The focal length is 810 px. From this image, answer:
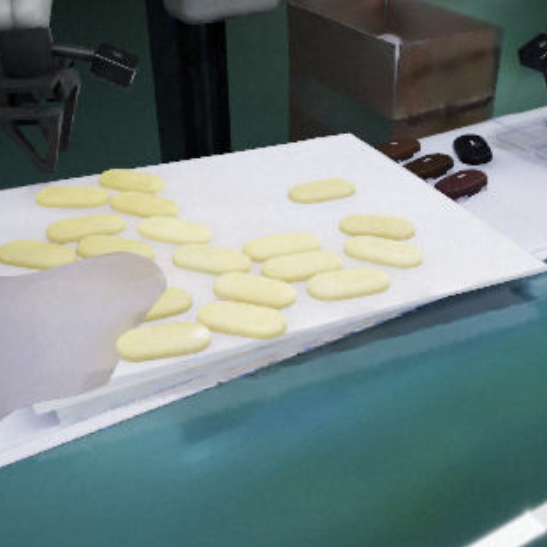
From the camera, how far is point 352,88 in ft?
7.821

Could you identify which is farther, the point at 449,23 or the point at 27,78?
the point at 449,23

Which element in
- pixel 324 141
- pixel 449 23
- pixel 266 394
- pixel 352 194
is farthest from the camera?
pixel 449 23

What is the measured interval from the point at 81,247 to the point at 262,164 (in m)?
0.294

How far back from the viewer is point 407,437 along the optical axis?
636 mm

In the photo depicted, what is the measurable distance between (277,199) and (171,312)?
0.263m

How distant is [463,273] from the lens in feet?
2.614

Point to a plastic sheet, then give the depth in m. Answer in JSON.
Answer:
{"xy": [71, 303], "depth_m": 0.729}

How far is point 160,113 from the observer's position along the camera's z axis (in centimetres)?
152.8

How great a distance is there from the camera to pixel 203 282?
786mm

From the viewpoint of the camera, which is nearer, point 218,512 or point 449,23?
point 218,512

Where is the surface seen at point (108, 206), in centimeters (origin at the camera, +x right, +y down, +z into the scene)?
(-18.3, -7.2, 93.2)

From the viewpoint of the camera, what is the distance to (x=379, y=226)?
2.829 ft

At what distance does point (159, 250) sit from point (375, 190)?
0.908ft

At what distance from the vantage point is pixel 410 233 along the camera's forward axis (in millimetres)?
858

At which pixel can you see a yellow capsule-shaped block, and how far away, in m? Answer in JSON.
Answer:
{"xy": [44, 201], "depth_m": 0.927}

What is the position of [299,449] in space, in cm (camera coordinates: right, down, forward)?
(2.1, 13.7, 62.5)

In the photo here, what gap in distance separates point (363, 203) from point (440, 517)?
45.4 cm

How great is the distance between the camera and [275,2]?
1325 millimetres
